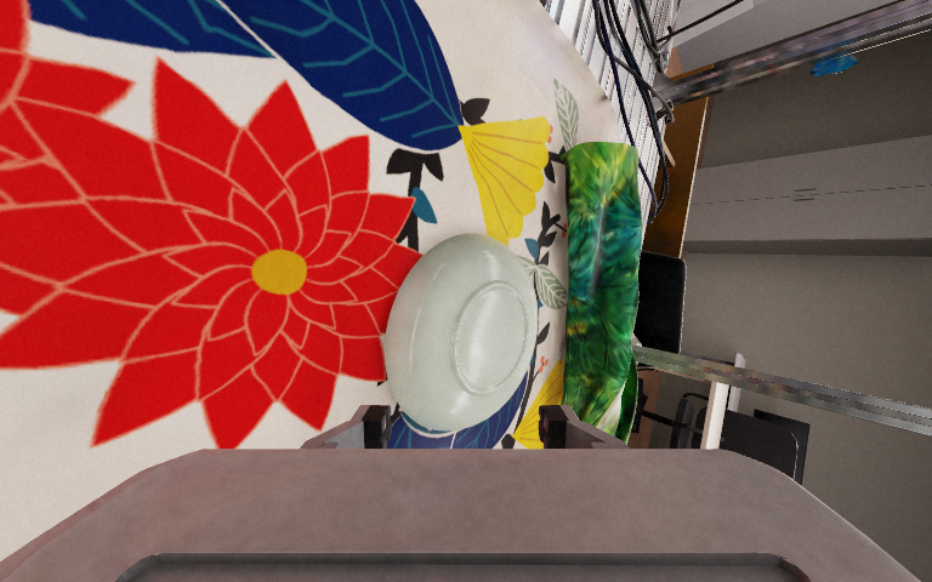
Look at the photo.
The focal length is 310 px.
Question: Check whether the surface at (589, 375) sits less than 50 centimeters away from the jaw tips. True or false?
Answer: true

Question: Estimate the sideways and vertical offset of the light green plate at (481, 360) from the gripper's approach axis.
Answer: 1.4 centimeters to the right; 1.5 centimeters down

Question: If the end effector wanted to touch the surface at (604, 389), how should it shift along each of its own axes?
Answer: 18.8 centimeters to the right; 10.3 centimeters down; 24.3 centimeters forward

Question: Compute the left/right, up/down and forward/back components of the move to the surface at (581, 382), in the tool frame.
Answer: 16.5 centimeters to the right; 10.2 centimeters down; 26.3 centimeters forward

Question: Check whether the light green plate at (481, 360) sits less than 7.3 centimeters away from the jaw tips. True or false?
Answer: false

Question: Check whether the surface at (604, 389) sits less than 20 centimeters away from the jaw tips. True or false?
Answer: false

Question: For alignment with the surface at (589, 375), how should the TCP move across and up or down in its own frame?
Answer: 17.2 centimeters to the right; 8.9 centimeters down

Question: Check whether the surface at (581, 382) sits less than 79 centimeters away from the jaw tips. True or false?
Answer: true

